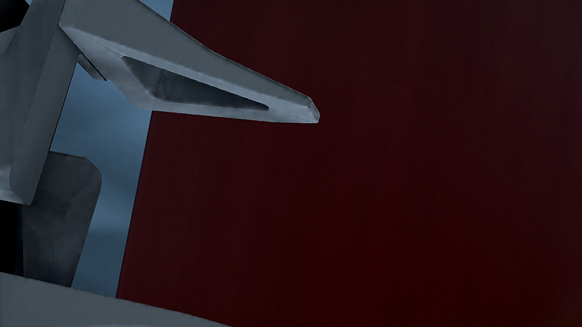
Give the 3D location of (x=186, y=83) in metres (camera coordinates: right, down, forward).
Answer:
(-0.034, -0.026, 0.566)

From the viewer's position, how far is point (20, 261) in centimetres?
55.7

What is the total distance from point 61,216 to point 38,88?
5.1cm

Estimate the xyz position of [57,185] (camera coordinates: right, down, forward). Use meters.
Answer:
(-0.074, 0.007, 0.559)

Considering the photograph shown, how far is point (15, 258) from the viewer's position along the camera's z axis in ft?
1.89

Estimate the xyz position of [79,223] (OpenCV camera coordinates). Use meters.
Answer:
(-0.068, 0.019, 0.566)

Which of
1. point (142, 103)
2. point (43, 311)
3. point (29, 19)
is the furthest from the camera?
point (142, 103)

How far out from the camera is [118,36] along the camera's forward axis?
526mm

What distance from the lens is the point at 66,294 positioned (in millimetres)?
502

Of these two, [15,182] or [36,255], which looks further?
[36,255]

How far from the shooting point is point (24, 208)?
0.56m

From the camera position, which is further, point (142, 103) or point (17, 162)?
point (142, 103)

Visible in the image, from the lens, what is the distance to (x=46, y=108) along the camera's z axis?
529mm

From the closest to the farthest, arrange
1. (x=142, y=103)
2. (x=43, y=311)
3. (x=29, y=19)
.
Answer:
(x=43, y=311)
(x=29, y=19)
(x=142, y=103)

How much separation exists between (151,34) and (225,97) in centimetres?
3.8

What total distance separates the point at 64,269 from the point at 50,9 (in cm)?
8.6

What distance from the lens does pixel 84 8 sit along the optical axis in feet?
1.73

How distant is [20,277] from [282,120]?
3.87 inches

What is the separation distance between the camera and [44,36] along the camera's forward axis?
528 mm

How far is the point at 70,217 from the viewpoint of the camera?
1.832 ft

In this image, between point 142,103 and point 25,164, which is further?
point 142,103

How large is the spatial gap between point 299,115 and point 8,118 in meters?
0.09

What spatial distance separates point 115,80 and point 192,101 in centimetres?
2.6
